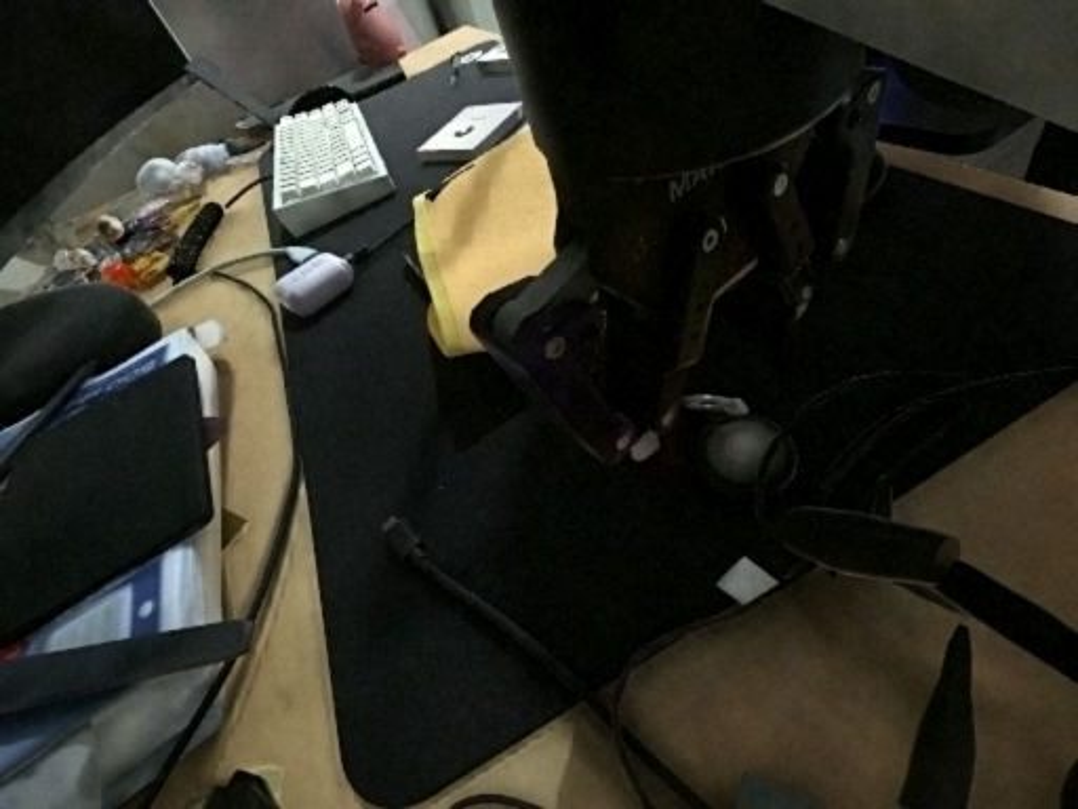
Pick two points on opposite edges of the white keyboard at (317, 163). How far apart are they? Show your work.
Actual size ≈ 12.8 cm
Endpoints: (273, 185), (372, 138)
Size in the image = √((372 − 273)² + (185 − 138)²) = 110 px
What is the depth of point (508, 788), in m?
0.186
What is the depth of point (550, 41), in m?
0.100
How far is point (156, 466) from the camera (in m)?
0.284
